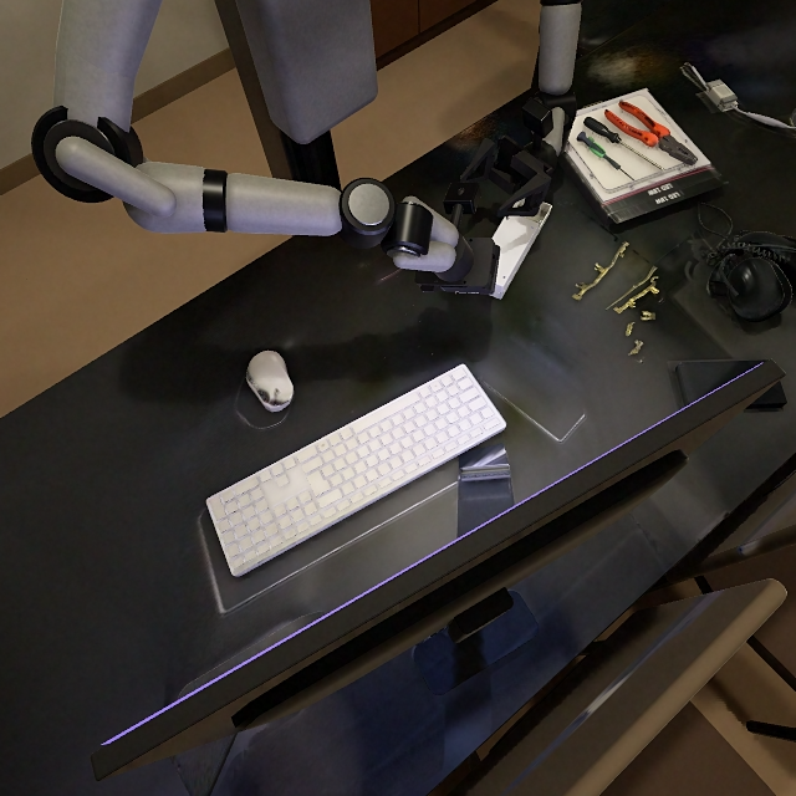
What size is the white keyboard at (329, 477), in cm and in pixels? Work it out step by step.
True span ≈ 43.0 cm
Opposite edges: (219, 539), (485, 392)
Apparent span = √((485 − 219)² + (539 − 392)²) = 304 px
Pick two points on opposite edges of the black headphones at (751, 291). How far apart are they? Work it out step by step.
True span ≈ 10.0 cm
Opposite edges: (751, 257), (751, 322)
Apparent span = 322 − 257 = 65 px
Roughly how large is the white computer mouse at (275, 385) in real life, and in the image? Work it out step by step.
True span ≈ 9.4 cm
Opposite edges: (255, 357), (289, 404)
Apparent span = √((289 − 255)² + (404 − 357)²) = 58 px
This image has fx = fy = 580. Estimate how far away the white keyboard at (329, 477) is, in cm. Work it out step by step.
Depth = focal length × true span ÷ apparent span = 580 × 43.0 ÷ 304 = 82.0 cm
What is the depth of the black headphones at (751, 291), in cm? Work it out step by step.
Depth = focal length × true span ÷ apparent span = 580 × 10.0 ÷ 65 = 89.2 cm
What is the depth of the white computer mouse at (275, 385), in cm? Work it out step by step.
Depth = focal length × true span ÷ apparent span = 580 × 9.4 ÷ 58 = 94.0 cm
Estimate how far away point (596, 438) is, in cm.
84.4
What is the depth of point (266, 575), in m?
0.79
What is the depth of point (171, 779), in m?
0.69
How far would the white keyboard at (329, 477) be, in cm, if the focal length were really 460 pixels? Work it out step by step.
Depth = focal length × true span ÷ apparent span = 460 × 43.0 ÷ 304 = 65.1 cm
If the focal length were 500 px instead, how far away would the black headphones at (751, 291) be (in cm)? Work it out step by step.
Depth = focal length × true span ÷ apparent span = 500 × 10.0 ÷ 65 = 76.9 cm
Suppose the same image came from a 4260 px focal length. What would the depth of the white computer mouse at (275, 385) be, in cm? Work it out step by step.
Depth = focal length × true span ÷ apparent span = 4260 × 9.4 ÷ 58 = 690.4 cm
